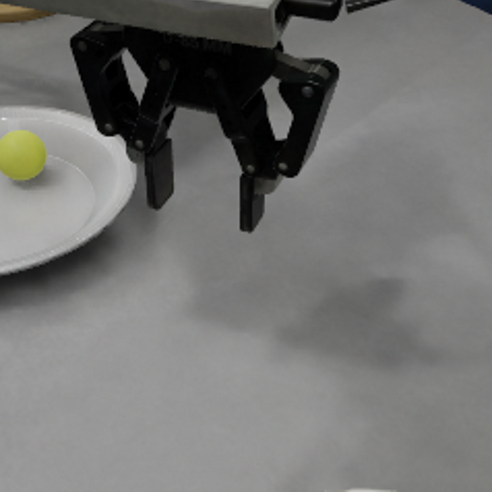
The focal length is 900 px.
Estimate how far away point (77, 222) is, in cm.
67.9
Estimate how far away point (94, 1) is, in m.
0.34
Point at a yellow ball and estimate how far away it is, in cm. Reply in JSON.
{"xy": [19, 145], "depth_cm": 69.9}
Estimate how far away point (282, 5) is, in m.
0.33
